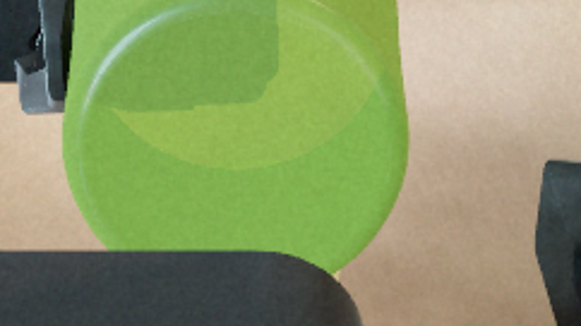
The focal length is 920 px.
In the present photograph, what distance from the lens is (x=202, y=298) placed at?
4.5 cm

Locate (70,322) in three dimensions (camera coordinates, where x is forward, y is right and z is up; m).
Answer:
(0.044, -0.011, -0.008)

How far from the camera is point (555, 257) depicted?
4.96 inches

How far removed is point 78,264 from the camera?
48 millimetres

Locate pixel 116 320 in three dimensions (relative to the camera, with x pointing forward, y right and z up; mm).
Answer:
(44, -8, -8)

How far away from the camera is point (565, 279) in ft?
0.40

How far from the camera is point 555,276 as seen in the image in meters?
0.13

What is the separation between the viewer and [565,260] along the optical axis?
0.12 m

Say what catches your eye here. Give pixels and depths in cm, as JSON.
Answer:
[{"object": "green plastic cup", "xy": [243, 17], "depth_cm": 13.7}]

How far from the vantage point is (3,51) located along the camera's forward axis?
0.929 feet

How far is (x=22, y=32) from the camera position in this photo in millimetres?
255
